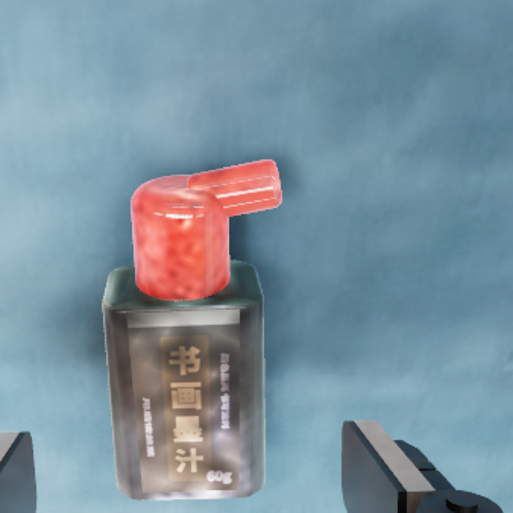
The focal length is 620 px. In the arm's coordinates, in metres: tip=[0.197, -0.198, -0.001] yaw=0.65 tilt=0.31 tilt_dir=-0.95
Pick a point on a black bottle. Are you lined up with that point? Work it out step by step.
Black bottle: at (202, 405)
Where the gripper would land: (185, 390)
Gap right in the picture ≈ 0.004 m
Gap up in the picture ≈ -0.006 m
Picture right, in the arm's axes = (cos(yaw), sin(yaw)) = (cos(0.65), sin(0.65)) = (0.796, 0.605)
Picture up, in the arm's axes = (-sin(yaw), cos(yaw)) = (-0.605, 0.796)
Move = gap right × picture right + gap up × picture up = 0.004 × (0.796, 0.605) + (-0.006) × (-0.605, 0.796) = (0.007, -0.002) m
Goal = tip + move = (0.197, -0.198) + (0.007, -0.002) = (0.204, -0.200) m
Distance to move = √(0.007² + (-0.002)²) = 0.007 m
Lined up (within 0.02 m)? 0.007 < 0.02, so yes
